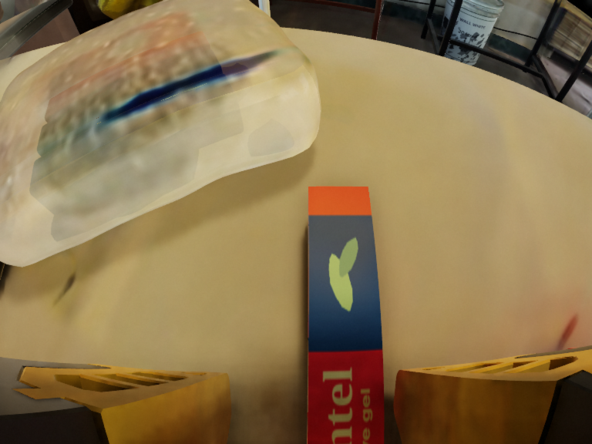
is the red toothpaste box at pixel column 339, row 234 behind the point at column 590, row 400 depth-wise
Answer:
yes
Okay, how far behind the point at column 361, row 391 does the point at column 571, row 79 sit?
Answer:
83.7 centimetres
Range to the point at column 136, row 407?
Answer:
2.6 centimetres
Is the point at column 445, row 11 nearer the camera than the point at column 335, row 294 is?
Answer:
no
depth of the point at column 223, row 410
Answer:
6.5 centimetres
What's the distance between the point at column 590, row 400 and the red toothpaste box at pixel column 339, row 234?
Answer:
7.6 centimetres
